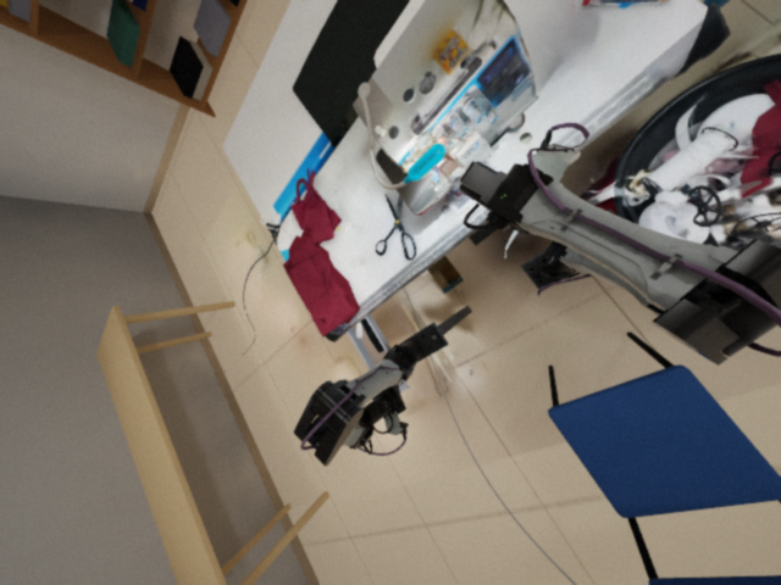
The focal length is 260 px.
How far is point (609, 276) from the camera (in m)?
0.372
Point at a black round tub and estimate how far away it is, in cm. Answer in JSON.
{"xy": [657, 134], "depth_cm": 67.7}
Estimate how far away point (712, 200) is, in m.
0.592
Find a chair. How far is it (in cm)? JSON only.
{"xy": [631, 432], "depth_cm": 78.3}
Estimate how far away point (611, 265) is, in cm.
26.8
